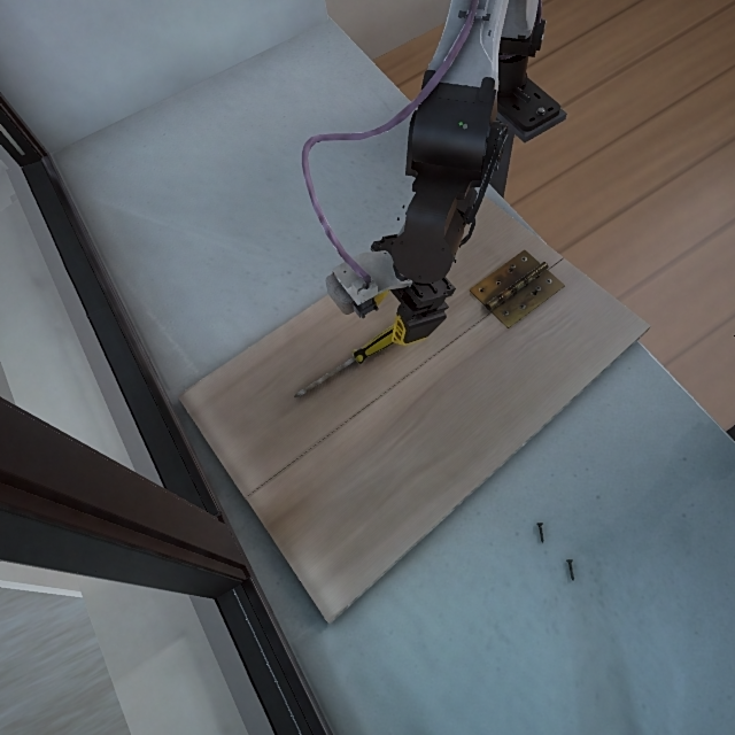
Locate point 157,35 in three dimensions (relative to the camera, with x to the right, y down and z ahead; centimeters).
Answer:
(-33.3, -52.8, 94.3)

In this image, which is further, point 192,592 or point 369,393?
point 369,393

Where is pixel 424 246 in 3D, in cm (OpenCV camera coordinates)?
(5.1, -10.8, 52.9)

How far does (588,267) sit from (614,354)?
999 mm

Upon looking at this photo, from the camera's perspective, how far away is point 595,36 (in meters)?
2.02

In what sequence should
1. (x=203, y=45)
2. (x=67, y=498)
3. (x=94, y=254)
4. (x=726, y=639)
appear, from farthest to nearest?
(x=203, y=45)
(x=94, y=254)
(x=726, y=639)
(x=67, y=498)

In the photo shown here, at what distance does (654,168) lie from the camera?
1765 millimetres

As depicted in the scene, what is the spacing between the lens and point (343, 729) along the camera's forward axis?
60.7 centimetres

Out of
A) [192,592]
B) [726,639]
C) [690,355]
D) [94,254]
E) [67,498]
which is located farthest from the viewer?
[690,355]

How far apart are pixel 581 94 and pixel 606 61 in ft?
0.57

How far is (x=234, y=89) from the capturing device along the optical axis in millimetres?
1026

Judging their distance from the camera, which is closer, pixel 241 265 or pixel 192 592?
pixel 192 592

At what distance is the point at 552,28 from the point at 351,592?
2.11m

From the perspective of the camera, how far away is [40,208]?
0.90 metres

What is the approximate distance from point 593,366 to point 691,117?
1.52 meters

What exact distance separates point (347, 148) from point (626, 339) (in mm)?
514

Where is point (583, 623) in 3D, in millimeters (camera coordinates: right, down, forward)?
(229, 270, 628)

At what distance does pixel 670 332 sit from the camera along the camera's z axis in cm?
154.3

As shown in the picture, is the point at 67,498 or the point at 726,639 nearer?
the point at 67,498

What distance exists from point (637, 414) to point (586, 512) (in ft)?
0.46

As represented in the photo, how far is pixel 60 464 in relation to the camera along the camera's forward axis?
1.169 feet

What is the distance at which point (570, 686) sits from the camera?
605mm

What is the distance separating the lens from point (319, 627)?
2.132 feet
